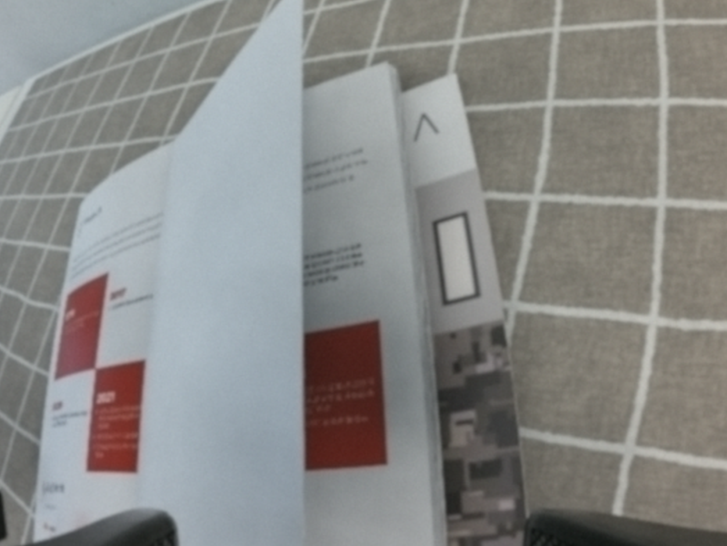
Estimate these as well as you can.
Operator: Is the spot at pixel (185, 316) further back in the scene than the spot at pixel (4, 236)?
(A) Yes
(B) No
Robot: B
Operator: In three-dimensional space, how far apart are the spot at pixel (466, 403) and the brochure seen at (492, 460)?
Robot: 2.0 cm
Operator: What's the straight distance from the spot at pixel (31, 480) over to the spot at pixel (4, 236)?
(A) 8.9 cm
(B) 21.7 cm
(C) 13.9 cm
Robot: B
Operator: I'd like to know which is nearer the camera: the spot at pixel (230, 47) or the brochure seen at (492, 460).
(A) the brochure seen at (492, 460)
(B) the spot at pixel (230, 47)
Robot: A
Operator: delta depth the spot at pixel (35, 121) vs the spot at pixel (282, 285)?
(A) 14.7 cm
(B) 63.2 cm
(C) 30.5 cm
Robot: C
